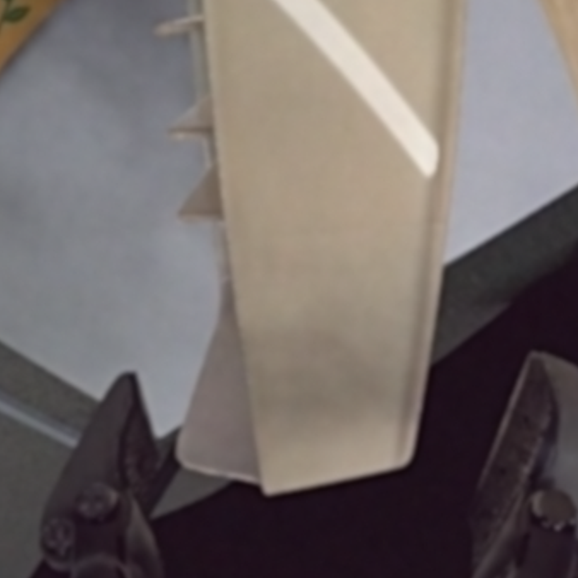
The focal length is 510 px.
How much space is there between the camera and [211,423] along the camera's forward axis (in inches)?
8.50

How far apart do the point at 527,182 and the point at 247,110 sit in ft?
1.153

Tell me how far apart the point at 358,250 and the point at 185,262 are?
287mm

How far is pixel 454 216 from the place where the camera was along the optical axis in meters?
0.394

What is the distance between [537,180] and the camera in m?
0.380

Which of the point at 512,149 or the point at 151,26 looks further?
the point at 512,149

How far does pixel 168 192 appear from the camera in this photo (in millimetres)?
349

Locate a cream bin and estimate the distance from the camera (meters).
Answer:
(324, 296), 0.124 meters

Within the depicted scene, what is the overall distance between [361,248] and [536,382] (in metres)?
0.050

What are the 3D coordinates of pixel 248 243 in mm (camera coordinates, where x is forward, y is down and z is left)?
(114, -10, 9)

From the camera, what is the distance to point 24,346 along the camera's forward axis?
0.414m

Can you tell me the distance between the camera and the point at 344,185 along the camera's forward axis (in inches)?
4.30

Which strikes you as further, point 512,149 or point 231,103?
point 512,149

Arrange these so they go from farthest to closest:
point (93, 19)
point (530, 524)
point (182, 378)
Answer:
1. point (182, 378)
2. point (93, 19)
3. point (530, 524)

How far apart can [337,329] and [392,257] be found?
2.4cm

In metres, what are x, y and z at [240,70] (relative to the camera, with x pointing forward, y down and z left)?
(0.093, -0.043, 0.010)

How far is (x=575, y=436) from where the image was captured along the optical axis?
0.246 ft

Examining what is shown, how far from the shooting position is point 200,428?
0.214 meters
